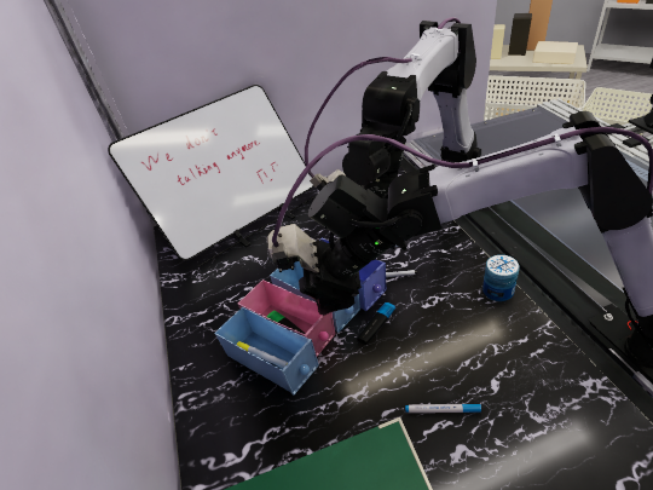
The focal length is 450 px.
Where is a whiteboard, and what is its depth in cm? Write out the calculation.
Location: (226, 166)
Endpoints: (147, 212), (288, 133)
Size in pixels = sqrt((288 - 147)^2 + (212 - 133)^2) = 162 px
Real size ≈ 41.7 cm
Distance from the camera = focal length * real size / size in pixels = 450 * 41.7 / 162 = 115.8 cm
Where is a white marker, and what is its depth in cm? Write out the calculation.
Location: (426, 408)
Endpoints: (405, 408), (463, 408)
Size in pixels = 463 - 405 = 58 px
Real size ≈ 9.3 cm
Distance from the camera = focal length * real size / size in pixels = 450 * 9.3 / 58 = 72.2 cm
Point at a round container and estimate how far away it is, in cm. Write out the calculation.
Location: (492, 294)
Endpoints: (482, 287), (515, 290)
Size in pixels = sqrt((515 - 482)^2 + (290 - 287)^2) = 33 px
Real size ≈ 6.2 cm
Distance from the camera = focal length * real size / size in pixels = 450 * 6.2 / 33 = 84.5 cm
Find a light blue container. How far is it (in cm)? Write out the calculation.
Location: (259, 336)
Endpoints: (226, 321), (311, 373)
Size in pixels = sqrt((311 - 226)^2 + (373 - 321)^2) = 100 px
Real size ≈ 18.6 cm
Distance from the camera = focal length * real size / size in pixels = 450 * 18.6 / 100 = 83.7 cm
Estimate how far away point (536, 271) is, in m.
0.95
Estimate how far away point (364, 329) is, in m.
0.86
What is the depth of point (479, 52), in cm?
131.6
